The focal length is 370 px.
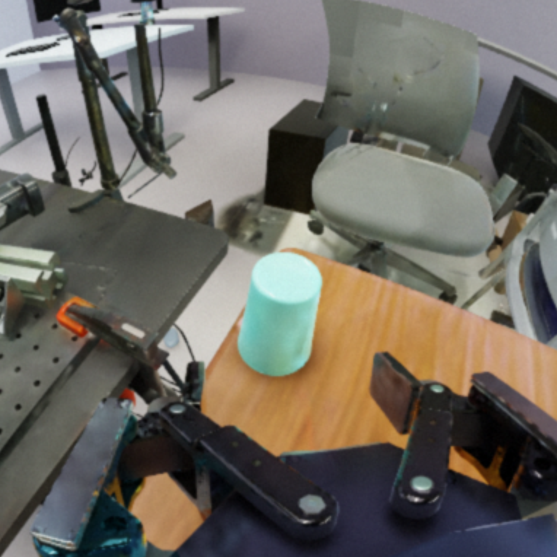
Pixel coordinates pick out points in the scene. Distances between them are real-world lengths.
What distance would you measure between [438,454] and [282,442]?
0.445ft

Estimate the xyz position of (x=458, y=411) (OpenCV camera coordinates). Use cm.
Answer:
(6.5, 4.5, 11.4)

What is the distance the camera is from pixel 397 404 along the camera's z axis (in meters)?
0.14

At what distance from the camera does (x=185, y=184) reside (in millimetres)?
1746

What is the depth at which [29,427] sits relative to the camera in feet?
0.70

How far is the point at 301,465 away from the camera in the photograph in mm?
85

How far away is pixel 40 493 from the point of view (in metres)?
0.19

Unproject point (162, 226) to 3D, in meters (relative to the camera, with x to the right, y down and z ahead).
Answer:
(-0.128, -0.059, 0.392)

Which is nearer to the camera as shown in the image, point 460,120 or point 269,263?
point 269,263

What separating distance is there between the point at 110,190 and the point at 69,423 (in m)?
0.31

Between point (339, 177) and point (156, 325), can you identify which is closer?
point (156, 325)

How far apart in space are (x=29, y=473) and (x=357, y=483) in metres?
0.24

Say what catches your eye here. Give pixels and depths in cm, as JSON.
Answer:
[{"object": "turquoise cup", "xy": [285, 311], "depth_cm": 18.9}]

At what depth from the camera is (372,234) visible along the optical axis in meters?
0.82

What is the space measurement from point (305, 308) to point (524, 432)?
0.12m

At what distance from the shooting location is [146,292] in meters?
0.32

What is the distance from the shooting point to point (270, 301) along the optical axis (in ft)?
0.61

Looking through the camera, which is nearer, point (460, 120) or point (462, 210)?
point (462, 210)
